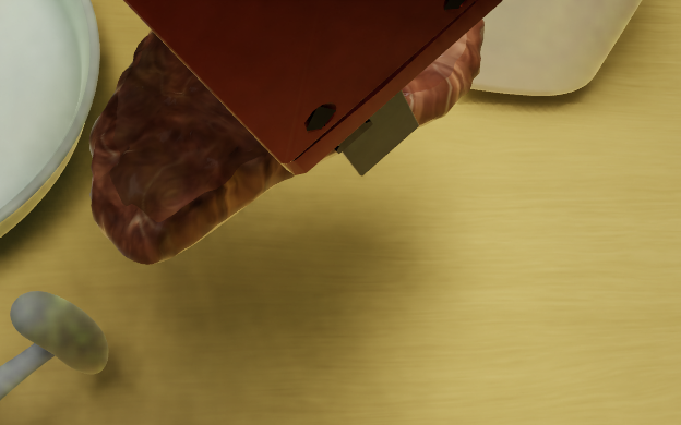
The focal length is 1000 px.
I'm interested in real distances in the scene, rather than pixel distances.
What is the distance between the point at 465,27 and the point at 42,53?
32.3 centimetres

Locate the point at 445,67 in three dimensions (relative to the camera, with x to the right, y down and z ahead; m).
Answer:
(0.028, -0.039, 0.269)

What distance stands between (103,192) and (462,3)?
123mm

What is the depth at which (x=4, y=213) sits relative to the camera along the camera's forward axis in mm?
362

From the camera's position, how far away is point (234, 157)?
0.242 m

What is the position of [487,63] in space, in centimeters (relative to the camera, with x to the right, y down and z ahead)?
(6.4, -6.5, 43.7)

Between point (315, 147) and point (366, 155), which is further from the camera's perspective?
point (366, 155)

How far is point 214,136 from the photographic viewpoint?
246mm

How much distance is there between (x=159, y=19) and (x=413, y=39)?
0.046 meters

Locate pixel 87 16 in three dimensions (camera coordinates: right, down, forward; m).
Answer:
(-0.105, -0.081, 0.412)

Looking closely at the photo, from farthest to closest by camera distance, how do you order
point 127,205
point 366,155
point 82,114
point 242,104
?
point 82,114 > point 366,155 > point 127,205 > point 242,104

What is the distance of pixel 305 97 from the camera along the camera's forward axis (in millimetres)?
132

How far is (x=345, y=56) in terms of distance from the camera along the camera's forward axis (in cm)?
13.1

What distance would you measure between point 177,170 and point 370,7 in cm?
12.2

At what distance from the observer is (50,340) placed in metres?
0.292

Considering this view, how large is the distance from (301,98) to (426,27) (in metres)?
0.021

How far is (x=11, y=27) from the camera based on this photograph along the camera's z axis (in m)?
0.437

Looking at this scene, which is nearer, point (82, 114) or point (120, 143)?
point (120, 143)

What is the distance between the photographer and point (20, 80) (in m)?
0.425

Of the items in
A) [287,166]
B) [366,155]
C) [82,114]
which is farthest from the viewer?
[82,114]

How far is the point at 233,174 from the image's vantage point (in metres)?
0.238

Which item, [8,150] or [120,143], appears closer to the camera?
[120,143]

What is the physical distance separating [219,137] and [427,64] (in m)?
0.108
